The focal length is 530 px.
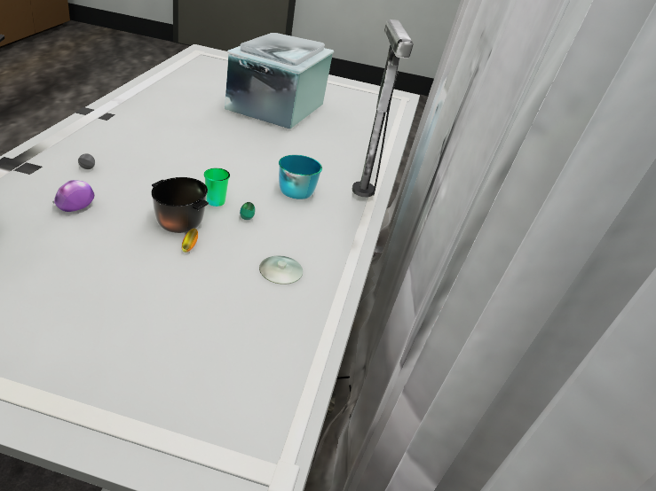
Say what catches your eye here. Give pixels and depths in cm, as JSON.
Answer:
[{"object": "blue container", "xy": [301, 183], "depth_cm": 130.3}, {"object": "black pot", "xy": [177, 215], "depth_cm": 110.6}, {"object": "purple toy", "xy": [80, 190], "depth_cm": 112.2}, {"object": "teal-grey box", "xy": [259, 66], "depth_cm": 158.7}, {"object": "pale green lid", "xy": [282, 265], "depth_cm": 108.4}, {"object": "green cup", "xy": [216, 176], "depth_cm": 125.7}]

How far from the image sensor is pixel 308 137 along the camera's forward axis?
164.9 cm

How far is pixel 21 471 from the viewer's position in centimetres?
144.5

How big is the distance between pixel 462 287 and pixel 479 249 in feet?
0.223

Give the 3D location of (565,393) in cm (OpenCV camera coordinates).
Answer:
(20.5, 12.8, 47.1)

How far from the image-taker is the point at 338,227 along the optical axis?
1.269 meters

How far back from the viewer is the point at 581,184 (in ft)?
1.691

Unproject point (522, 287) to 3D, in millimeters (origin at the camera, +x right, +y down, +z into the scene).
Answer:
(211, 46, 591)

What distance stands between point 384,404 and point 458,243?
0.392 m

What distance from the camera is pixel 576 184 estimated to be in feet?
1.708

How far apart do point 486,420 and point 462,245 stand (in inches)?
9.99

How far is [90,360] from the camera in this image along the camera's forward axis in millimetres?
836

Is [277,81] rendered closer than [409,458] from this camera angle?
No

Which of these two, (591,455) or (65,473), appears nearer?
(591,455)

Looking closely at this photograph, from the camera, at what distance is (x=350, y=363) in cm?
191.1

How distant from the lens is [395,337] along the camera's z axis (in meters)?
1.221

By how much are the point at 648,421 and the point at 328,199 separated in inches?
39.68

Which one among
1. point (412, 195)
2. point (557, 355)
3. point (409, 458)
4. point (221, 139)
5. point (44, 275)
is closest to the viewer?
point (557, 355)
